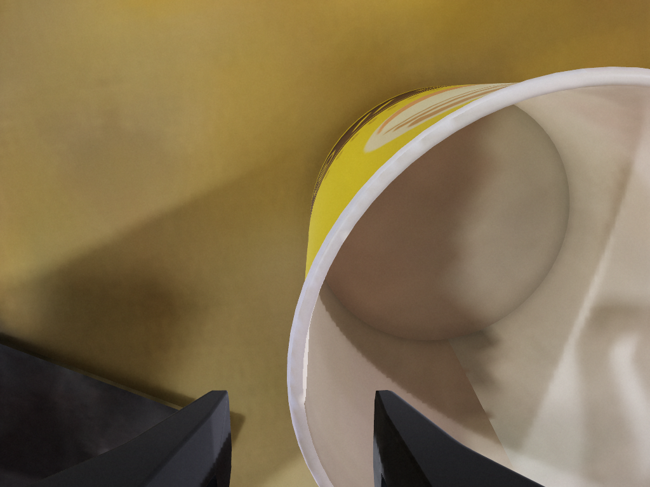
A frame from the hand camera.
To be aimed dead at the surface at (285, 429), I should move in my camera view down.
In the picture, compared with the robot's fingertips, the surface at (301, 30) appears higher.
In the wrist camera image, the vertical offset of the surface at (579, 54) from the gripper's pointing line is 2 inches up.
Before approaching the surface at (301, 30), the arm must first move 0 inches to the left and 2 inches up.
